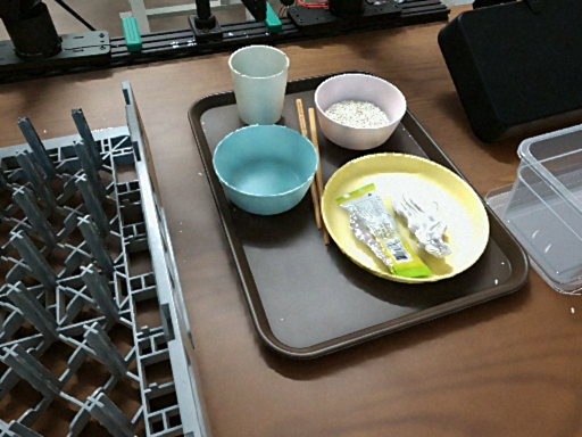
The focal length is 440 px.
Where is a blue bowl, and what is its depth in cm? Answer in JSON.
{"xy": [289, 162], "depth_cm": 54.9}
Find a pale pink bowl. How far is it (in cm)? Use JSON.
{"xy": [323, 100], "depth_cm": 60.1}
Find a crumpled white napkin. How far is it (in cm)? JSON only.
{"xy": [423, 214], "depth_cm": 47.6}
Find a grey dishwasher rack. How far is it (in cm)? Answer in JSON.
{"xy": [117, 154], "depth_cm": 54.6}
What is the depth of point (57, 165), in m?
0.530
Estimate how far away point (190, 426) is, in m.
0.269
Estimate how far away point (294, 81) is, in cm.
65.1
